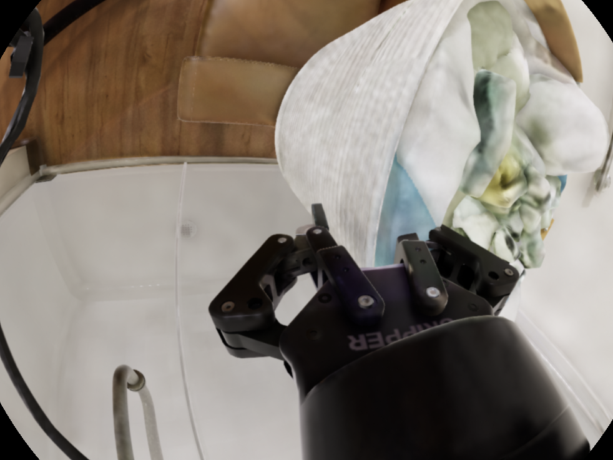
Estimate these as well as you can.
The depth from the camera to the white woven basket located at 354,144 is 14 cm.
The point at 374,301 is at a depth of 8 cm.
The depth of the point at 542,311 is 40 cm.
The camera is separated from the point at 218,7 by 39 cm.
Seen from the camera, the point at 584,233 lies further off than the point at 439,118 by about 22 cm.
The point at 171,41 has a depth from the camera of 67 cm.
